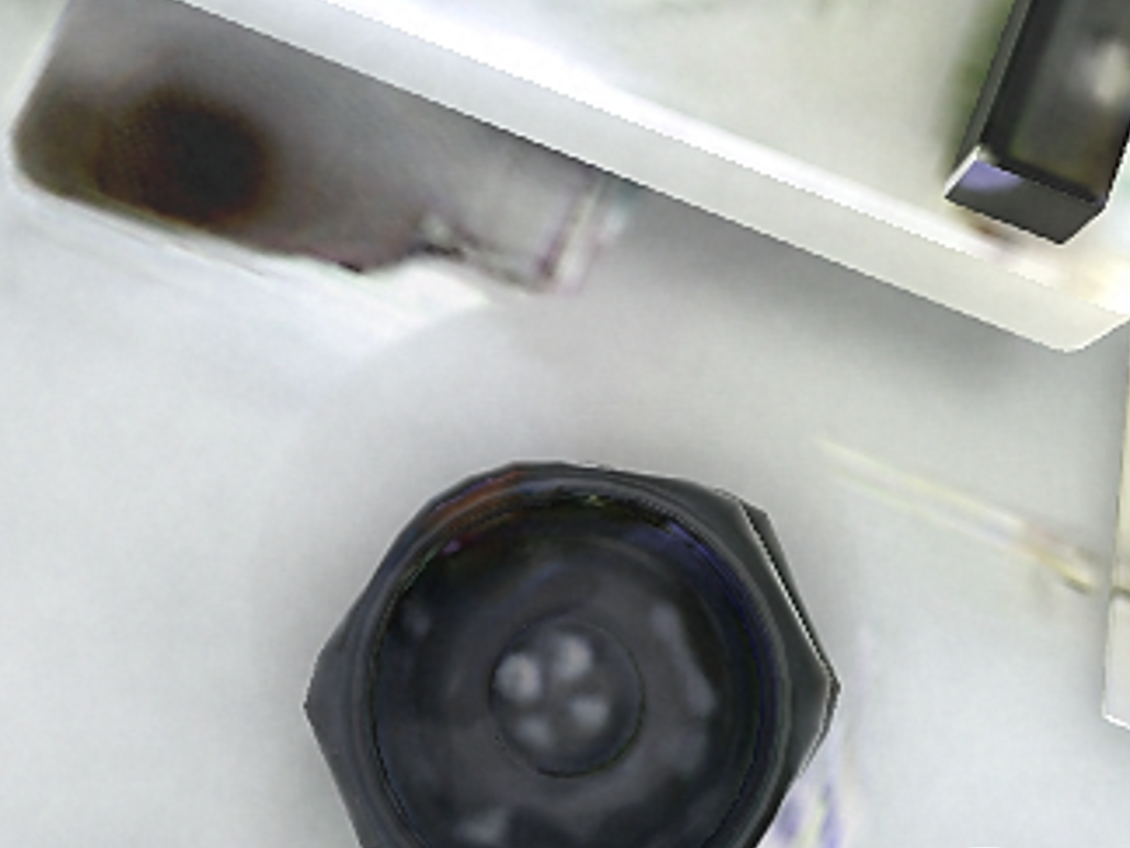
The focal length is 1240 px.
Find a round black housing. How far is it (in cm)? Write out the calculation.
Position in the image: (566, 668)
Opposite edges: (341, 797), (791, 604)
Span in the image = sqrt((791 - 341)^2 + (797 - 604)^2) = 490 px
Real span ≈ 5.1 cm
Depth = focal length * real span / span in the image = 1240 * 5.1 / 490 = 12.9 cm
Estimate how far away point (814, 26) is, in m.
0.13
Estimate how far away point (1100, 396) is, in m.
0.16
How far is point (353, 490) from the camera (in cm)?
15.9
